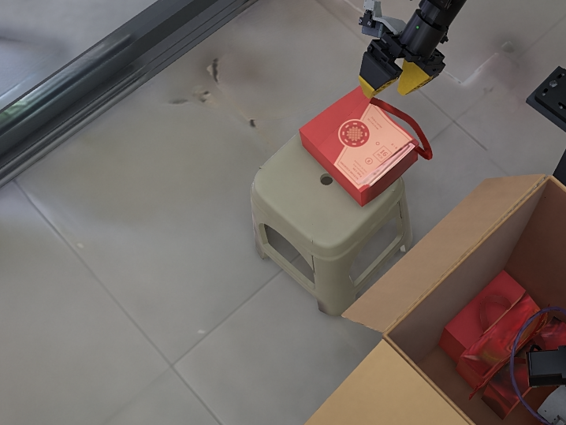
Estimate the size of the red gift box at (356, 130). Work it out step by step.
Real size ≈ 17.1 cm
Opposite edges: (336, 101), (393, 182)
Size in pixels = sqrt((393 - 336)^2 + (182 - 101)^2) = 99 px
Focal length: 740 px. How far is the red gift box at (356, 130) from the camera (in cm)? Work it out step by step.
Distance = focal length * real size / size in pixels = 740 * 17.1 / 99 = 127.8 cm
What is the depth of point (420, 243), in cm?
114.8
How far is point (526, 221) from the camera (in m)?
1.188
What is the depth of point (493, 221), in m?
1.027
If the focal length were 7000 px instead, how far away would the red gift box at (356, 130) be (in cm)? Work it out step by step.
Distance = focal length * real size / size in pixels = 7000 * 17.1 / 99 = 1209.1 cm
